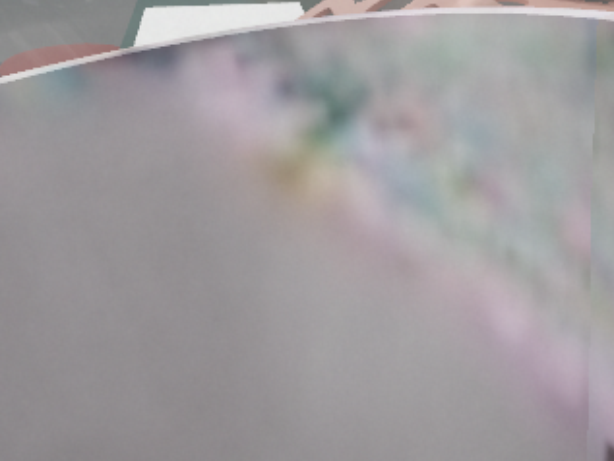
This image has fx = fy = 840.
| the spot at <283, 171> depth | 5in |
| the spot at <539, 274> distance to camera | 4in |
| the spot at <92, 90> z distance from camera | 4in |
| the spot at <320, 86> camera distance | 4in |
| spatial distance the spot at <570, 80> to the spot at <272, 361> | 2in |
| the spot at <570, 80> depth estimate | 4in |
